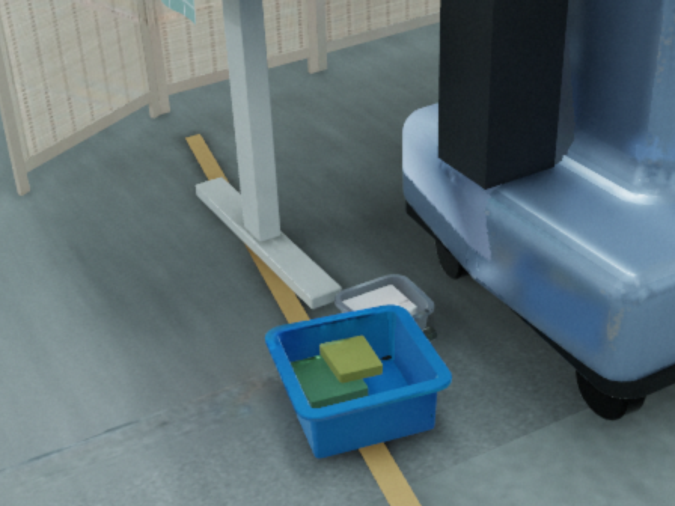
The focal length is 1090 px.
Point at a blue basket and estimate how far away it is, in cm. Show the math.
Pixel: (348, 428)
Endpoints: (287, 395), (439, 355)
Apparent size = √((439 − 287)² + (395 − 355)²) = 157 px
Actual size ≈ 26.5 cm
Distance from the camera = focal length × actual size / apparent size = 1090 × 26.5 / 157 = 184.0 cm
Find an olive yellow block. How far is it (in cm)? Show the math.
Pixel: (357, 357)
Endpoints: (327, 364), (375, 353)
Apparent size = √((375 − 327)² + (364 − 353)²) = 49 px
Actual size ≈ 8.4 cm
Distance from the camera = focal length × actual size / apparent size = 1090 × 8.4 / 49 = 186.9 cm
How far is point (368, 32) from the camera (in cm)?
310.9
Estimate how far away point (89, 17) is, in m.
2.644
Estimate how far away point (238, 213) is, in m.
2.413
